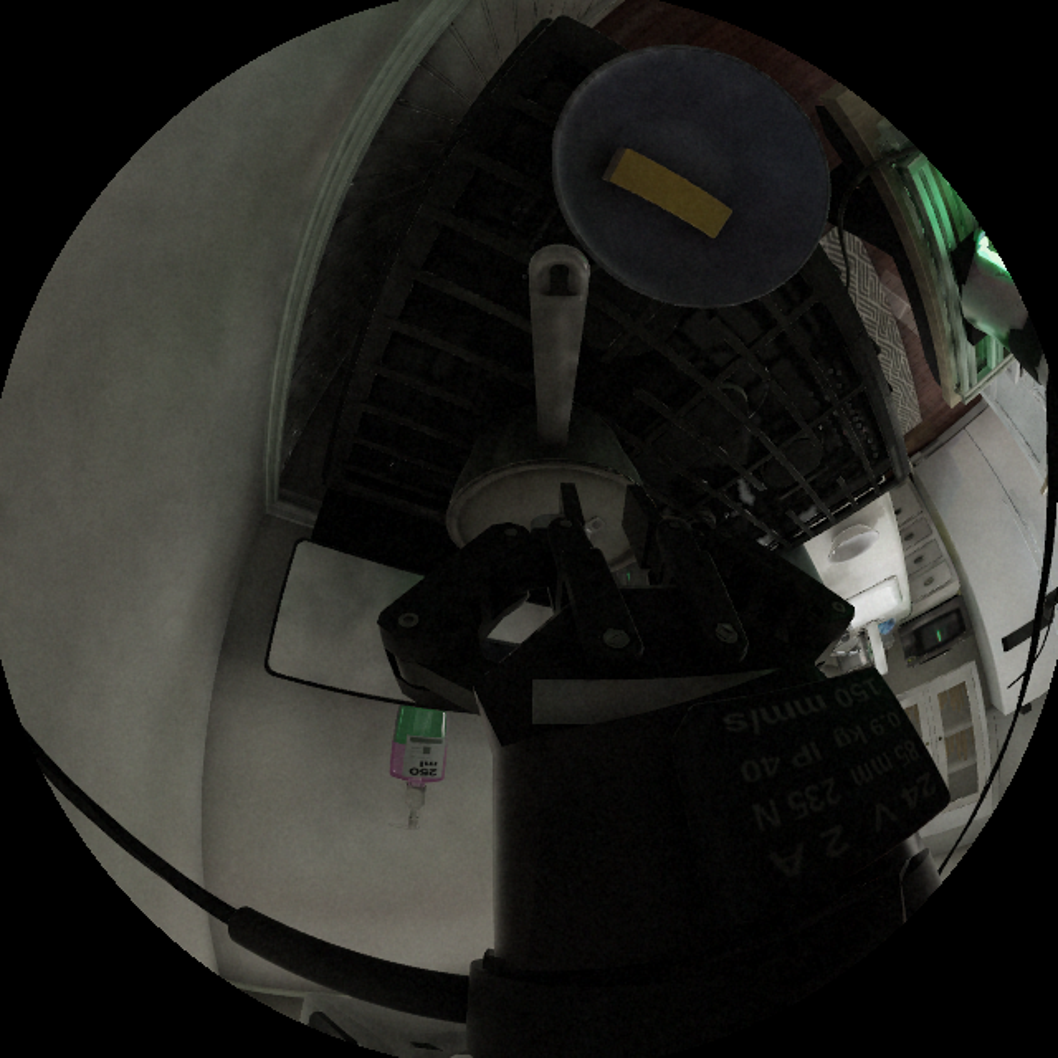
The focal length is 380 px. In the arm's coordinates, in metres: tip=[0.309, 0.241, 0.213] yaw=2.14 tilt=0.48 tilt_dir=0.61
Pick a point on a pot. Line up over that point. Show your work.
Pot: at (561, 437)
Where the gripper would land: (562, 297)
Offset right in the image: about -0.008 m
Offset up in the image: about -0.048 m
Image right, in the arm's axes = (cos(yaw), sin(yaw)) = (cos(2.14), sin(2.14)) = (-0.539, 0.842)
Image up, in the arm's axes = (-sin(yaw), cos(yaw)) = (-0.842, -0.539)
Move = offset right * image right + offset up * image up = -0.008 * (-0.539, 0.842) + (-0.048) * (-0.842, -0.539) = (0.045, 0.019) m
New position = tip + move = (0.309, 0.241) + (0.045, 0.019) = (0.354, 0.260) m
Length of the move = sqrt(0.045^2 + 0.019^2) = 0.049 m
Lined up to begin with (within 0.02 m)? 0.049 >= 0.02, so no
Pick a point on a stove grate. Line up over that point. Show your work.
Stove grate: at (437, 199)
Where the gripper would land: (562, 297)
Offset right in the image: about -0.095 m
Offset up in the image: about 0.109 m
Image right, in the arm's axes = (cos(yaw), sin(yaw)) = (cos(2.14), sin(2.14)) = (-0.539, 0.842)
Image up, in the arm's axes = (-sin(yaw), cos(yaw)) = (-0.842, -0.539)
Move = offset right * image right + offset up * image up = -0.095 * (-0.539, 0.842) + 0.109 * (-0.842, -0.539) = (-0.041, -0.139) m
New position = tip + move = (0.309, 0.241) + (-0.041, -0.139) = (0.268, 0.102) m
Length of the move = sqrt((-0.041)^2 + (-0.139)^2) = 0.145 m
Lined up to begin with (within 0.02 m)? 0.145 >= 0.02, so no
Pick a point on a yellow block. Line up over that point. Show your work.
Yellow block: at (633, 179)
Where the gripper would land: (562, 297)
Offset right in the image: about 0.031 m
Offset up in the image: about 0.127 m
Image right, in the arm's axes = (cos(yaw), sin(yaw)) = (cos(2.14), sin(2.14)) = (-0.539, 0.842)
Image up, in the arm's axes = (-sin(yaw), cos(yaw)) = (-0.842, -0.539)
Move = offset right * image right + offset up * image up = 0.031 * (-0.539, 0.842) + 0.127 * (-0.842, -0.539) = (-0.124, -0.042) m
New position = tip + move = (0.309, 0.241) + (-0.124, -0.042) = (0.185, 0.199) m
Length of the move = sqrt((-0.124)^2 + (-0.042)^2) = 0.131 m
Lined up to begin with (within 0.02 m)? 0.131 >= 0.02, so no
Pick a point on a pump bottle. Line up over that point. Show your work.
Pump bottle: at (412, 749)
Where the gripper would land: (562, 297)
Offset right in the image: about -0.174 m
Offset up in the image: about -0.339 m
Image right, in the arm's axes = (cos(yaw), sin(yaw)) = (cos(2.14), sin(2.14)) = (-0.539, 0.842)
Image up, in the arm's axes = (-sin(yaw), cos(yaw)) = (-0.842, -0.539)
Move = offset right * image right + offset up * image up = -0.174 * (-0.539, 0.842) + (-0.339) * (-0.842, -0.539) = (0.379, 0.036) m
New position = tip + move = (0.309, 0.241) + (0.379, 0.036) = (0.688, 0.277) m
Length of the move = sqrt(0.379^2 + 0.036^2) = 0.381 m
Lined up to begin with (within 0.02 m)? 0.381 >= 0.02, so no
